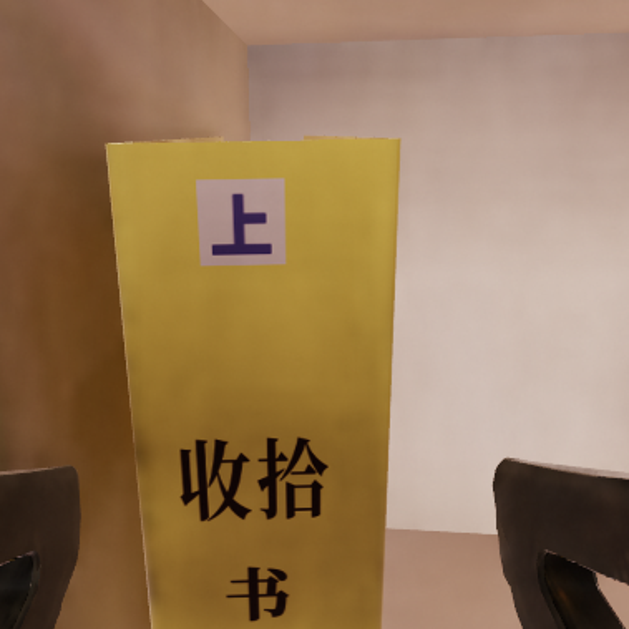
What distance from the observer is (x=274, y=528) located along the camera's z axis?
8.3 cm

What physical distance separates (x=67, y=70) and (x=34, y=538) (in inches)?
3.19

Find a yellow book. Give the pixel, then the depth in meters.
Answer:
(236,286), 0.071 meters

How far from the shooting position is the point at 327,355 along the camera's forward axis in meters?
0.075

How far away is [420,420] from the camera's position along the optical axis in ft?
1.232

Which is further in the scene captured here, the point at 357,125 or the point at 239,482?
the point at 357,125

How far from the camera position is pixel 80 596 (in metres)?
0.112

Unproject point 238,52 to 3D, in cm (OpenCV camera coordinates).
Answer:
(-4.0, -13.7, 27.5)

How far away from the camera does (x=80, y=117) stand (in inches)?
4.10

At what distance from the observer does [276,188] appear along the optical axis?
67 millimetres

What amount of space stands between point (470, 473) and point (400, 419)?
0.204ft

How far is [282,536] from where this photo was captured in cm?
8.4

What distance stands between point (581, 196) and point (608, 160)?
0.024m

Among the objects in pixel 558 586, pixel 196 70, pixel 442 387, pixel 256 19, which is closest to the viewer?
pixel 558 586

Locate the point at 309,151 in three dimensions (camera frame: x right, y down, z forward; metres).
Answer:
(-0.001, -0.020, 0.066)

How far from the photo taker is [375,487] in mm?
82

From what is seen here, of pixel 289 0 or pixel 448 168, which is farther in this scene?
pixel 448 168
